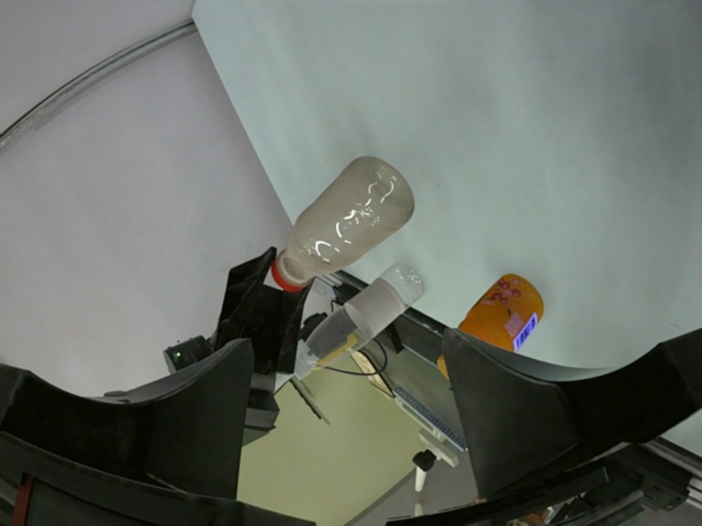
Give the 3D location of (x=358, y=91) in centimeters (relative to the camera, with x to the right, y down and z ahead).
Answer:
(0.8, -19.6, 34.4)

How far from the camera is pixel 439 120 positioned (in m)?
0.280

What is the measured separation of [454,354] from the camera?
5.03 inches

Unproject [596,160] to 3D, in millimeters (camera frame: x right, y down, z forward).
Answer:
(170, -71, 178)

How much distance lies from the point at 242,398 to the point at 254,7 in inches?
20.45

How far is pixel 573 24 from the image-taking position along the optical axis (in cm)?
13.2

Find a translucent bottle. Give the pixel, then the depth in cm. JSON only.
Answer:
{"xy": [344, 204], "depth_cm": 21.2}

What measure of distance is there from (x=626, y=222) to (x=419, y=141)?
21.2cm

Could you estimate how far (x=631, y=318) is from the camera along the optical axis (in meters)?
0.211

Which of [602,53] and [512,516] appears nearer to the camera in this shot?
[512,516]

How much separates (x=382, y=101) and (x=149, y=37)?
2.225 feet

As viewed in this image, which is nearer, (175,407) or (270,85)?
(175,407)

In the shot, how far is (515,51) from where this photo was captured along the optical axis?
0.585ft

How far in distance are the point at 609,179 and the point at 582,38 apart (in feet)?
0.322

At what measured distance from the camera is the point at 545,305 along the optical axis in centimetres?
30.0

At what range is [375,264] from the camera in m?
0.596

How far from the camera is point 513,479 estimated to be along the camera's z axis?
7.2 centimetres

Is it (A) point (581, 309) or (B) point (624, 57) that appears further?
(A) point (581, 309)
